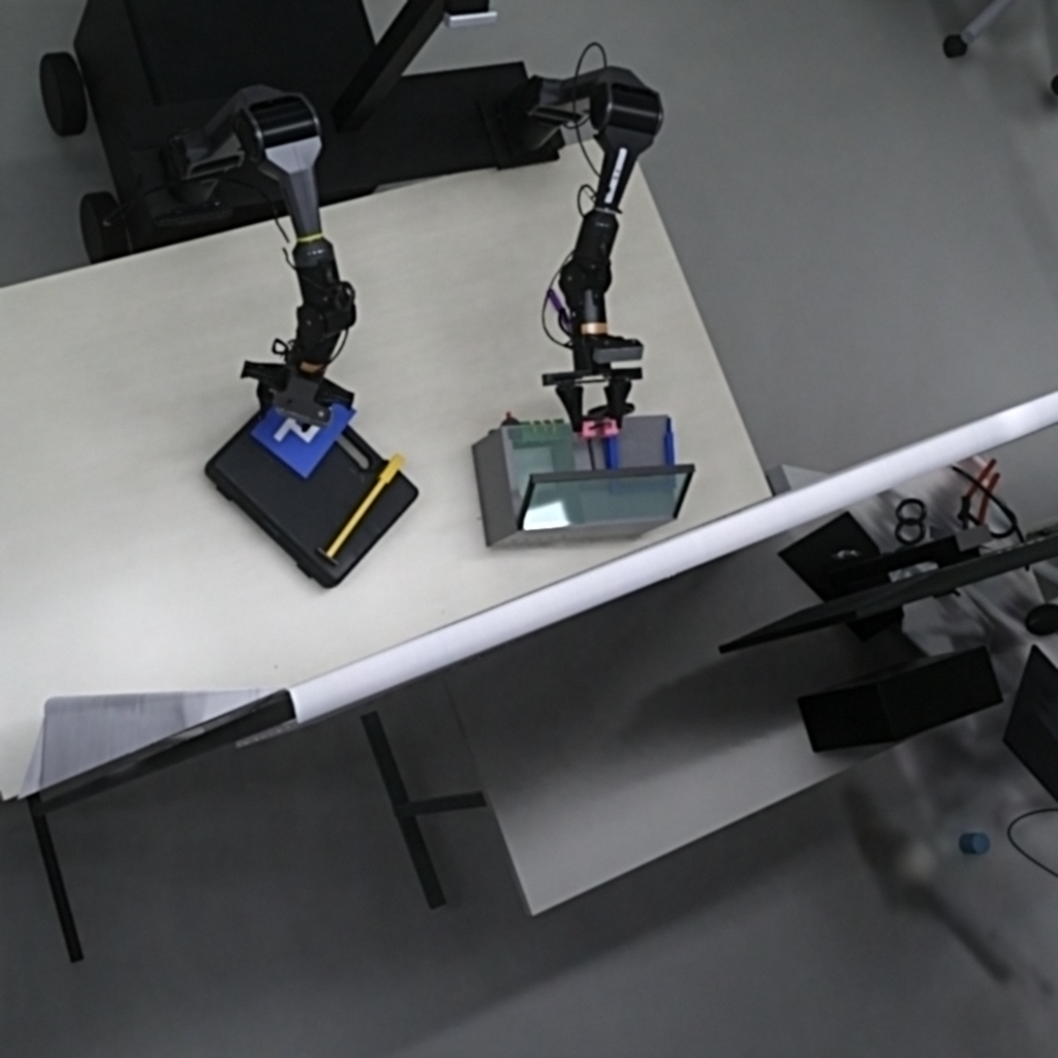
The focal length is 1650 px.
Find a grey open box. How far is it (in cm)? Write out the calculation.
Location: (551, 466)
Edge pixels: (478, 491), (674, 462)
Apparent size = √((674 - 478)² + (491 - 462)²) = 198 px
Physical size ≈ 32.1 cm
Distance from the camera = focal length × physical size / apparent size = 1650 × 32.1 / 198 = 267.5 cm
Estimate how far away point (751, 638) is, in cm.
252.7
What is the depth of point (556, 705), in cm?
265.3
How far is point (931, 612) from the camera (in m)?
2.983
